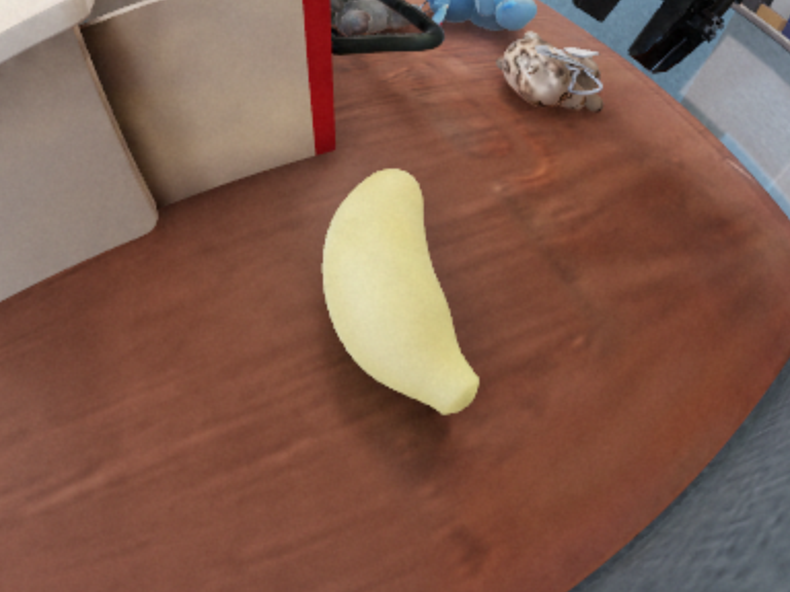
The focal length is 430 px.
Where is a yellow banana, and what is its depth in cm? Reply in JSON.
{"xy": [396, 290], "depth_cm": 10.9}
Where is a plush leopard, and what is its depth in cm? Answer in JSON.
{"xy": [550, 87], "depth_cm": 18.6}
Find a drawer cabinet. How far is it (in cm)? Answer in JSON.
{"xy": [13, 128], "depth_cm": 8.9}
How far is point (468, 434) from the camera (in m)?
0.126
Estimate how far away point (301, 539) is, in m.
0.110
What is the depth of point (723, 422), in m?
0.129
